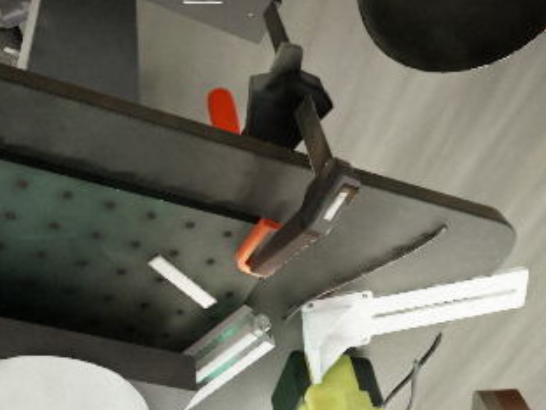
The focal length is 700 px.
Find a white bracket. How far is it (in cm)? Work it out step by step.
Location: (324, 326)
Edges: (304, 345), (503, 269)
Size in the image = sqrt((503 - 304)**2 + (345 - 269)**2) = 213 px
Actual size ~ 16.0 cm
Depth = focal length * actual size / size in the image = 700 * 16.0 / 213 = 52.6 cm
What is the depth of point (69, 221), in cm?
41.7
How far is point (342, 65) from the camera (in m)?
1.324
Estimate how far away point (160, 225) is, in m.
0.429
